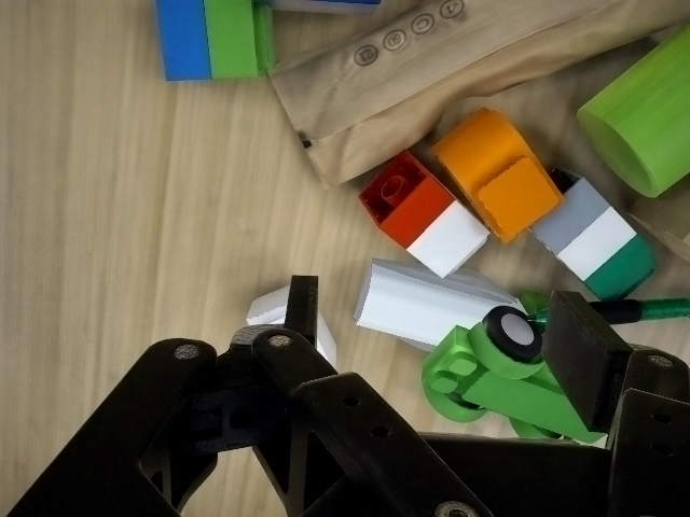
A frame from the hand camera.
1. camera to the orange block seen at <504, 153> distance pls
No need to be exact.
Around 24 centimeters
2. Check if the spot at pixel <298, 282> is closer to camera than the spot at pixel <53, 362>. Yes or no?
Yes
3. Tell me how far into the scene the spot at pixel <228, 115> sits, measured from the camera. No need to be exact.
Around 28 centimeters
